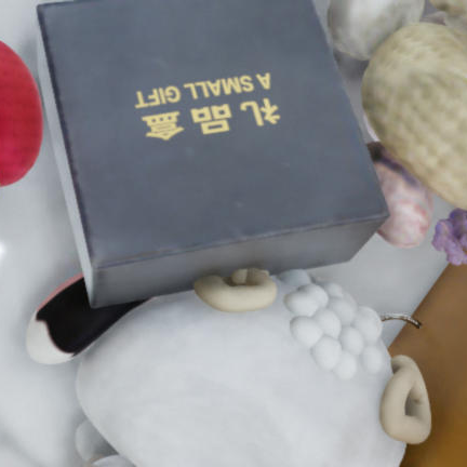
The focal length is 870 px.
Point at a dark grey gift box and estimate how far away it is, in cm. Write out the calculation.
Pixel: (175, 121)
Edge pixels: (56, 158), (351, 104)
Apparent size = √((351 − 56)² + (158 − 104)²) = 300 px
Real size ≈ 7.4 cm
Depth = focal length × real size / apparent size = 870 × 7.4 / 300 = 21.5 cm
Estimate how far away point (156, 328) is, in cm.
21.3
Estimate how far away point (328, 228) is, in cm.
20.7
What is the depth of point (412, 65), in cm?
21.0
